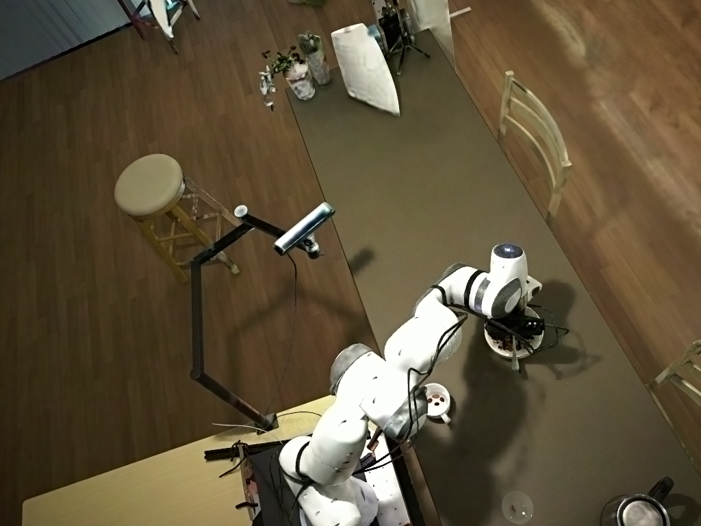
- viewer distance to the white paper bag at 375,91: 2.22 m
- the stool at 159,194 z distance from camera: 2.65 m
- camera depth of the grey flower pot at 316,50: 2.23 m
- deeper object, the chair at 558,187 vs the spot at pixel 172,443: the spot at pixel 172,443
